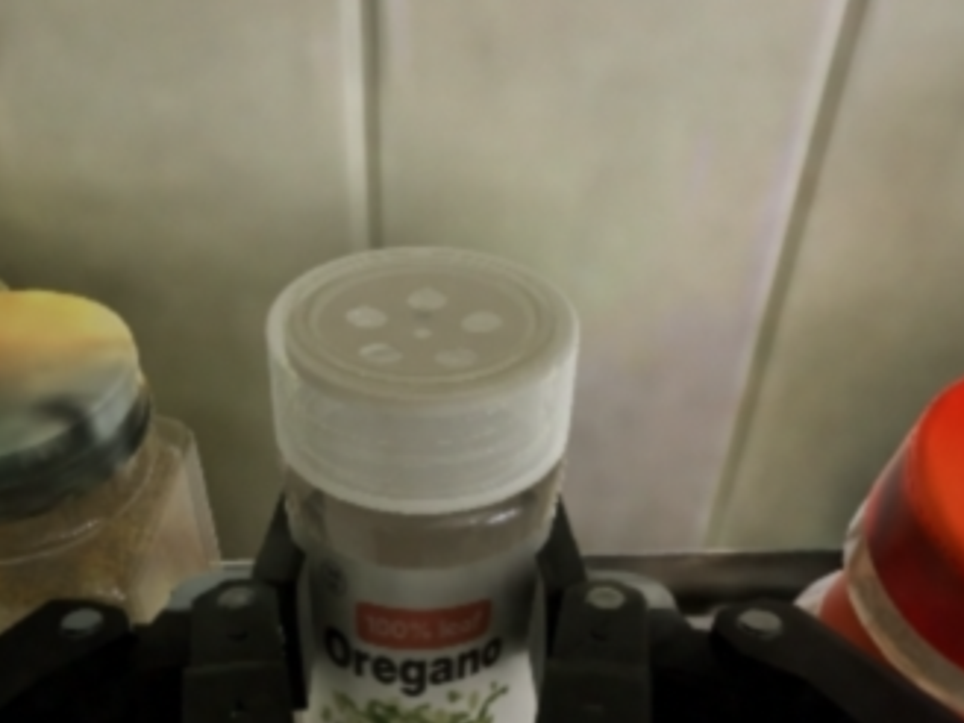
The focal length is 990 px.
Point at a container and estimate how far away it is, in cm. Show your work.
Pixel: (357, 404)
Edges: (271, 380), (572, 380)
Size in the image = 572 − 271 = 301 px
Physical size ≈ 4.0 cm
Distance from the camera = focal length × physical size / size in the image = 990 × 4.0 / 301 = 13.2 cm
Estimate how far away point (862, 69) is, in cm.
17.5
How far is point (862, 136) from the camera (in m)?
0.18
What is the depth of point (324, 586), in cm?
14.6
